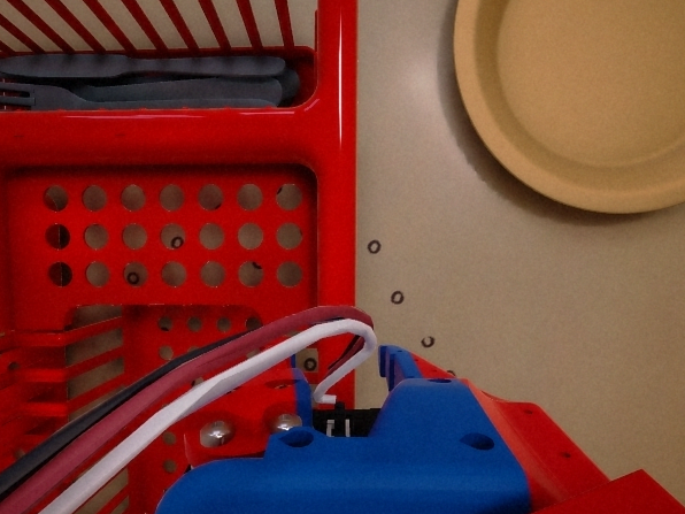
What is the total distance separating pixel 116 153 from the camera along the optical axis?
0.143 metres

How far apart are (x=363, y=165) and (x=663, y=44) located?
160 millimetres

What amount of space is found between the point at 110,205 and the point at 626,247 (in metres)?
0.250

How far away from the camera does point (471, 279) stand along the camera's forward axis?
21.0 centimetres

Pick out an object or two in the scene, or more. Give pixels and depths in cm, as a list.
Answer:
- grey fork (178, 89): 19.2 cm
- grey knife (78, 61): 19.3 cm
- red dish rack (133, 152): 14.2 cm

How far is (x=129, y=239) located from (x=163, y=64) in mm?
92

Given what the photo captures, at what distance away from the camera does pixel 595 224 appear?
20.7 cm

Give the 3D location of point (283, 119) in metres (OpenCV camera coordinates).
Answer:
(-0.021, -0.048, 0.137)

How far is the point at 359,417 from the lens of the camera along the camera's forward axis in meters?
0.072

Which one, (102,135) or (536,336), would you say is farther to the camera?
(536,336)

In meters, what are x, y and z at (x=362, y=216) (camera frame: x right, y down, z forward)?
(0.011, -0.021, 0.210)

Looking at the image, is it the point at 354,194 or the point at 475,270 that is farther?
the point at 475,270

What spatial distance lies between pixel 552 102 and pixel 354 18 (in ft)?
0.395

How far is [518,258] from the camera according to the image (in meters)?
0.209

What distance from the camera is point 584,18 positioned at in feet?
0.648

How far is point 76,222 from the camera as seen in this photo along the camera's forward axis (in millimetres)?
162

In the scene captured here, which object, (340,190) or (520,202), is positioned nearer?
(340,190)

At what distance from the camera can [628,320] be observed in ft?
0.686
